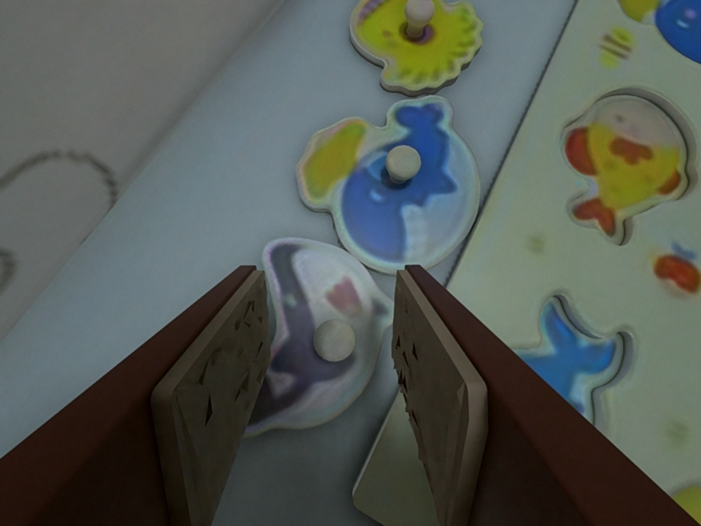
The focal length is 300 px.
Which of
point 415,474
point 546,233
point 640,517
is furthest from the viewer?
point 546,233

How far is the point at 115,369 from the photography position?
3.1cm

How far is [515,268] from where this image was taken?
10.3 cm

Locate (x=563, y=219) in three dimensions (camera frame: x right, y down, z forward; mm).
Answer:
(76, -16, 108)

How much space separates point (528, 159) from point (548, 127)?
1.8 cm

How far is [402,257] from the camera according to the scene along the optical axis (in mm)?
107

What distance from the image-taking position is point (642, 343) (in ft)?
0.321

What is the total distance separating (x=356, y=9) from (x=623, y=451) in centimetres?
19.1

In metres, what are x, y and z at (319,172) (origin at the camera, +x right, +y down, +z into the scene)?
(-0.012, -0.034, 0.114)

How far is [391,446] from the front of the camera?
0.088 m

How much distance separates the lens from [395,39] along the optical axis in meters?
0.131

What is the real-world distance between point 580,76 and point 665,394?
12.1 centimetres

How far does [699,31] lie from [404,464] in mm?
222

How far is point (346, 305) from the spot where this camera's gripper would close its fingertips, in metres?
0.032

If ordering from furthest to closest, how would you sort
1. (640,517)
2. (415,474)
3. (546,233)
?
1. (546,233)
2. (415,474)
3. (640,517)

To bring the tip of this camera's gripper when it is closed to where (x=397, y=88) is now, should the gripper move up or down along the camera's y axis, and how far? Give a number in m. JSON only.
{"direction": "up", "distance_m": 0.085}

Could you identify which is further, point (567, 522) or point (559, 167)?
point (559, 167)

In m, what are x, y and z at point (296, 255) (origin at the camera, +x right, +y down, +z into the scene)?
(-0.019, -0.002, 0.106)

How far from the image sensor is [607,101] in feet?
0.414

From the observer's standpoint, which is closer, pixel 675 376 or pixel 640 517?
pixel 640 517

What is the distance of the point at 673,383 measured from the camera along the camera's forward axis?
0.312ft

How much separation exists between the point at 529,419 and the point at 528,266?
0.300 ft

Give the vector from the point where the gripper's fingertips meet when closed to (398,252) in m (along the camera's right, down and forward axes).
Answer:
(0.021, -0.016, 0.037)

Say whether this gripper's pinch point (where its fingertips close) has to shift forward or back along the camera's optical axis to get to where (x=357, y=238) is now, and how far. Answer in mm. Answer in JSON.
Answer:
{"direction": "forward", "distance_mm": 38}

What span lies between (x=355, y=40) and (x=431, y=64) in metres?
0.034

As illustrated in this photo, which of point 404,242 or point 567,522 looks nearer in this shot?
point 567,522

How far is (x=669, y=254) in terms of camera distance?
106mm
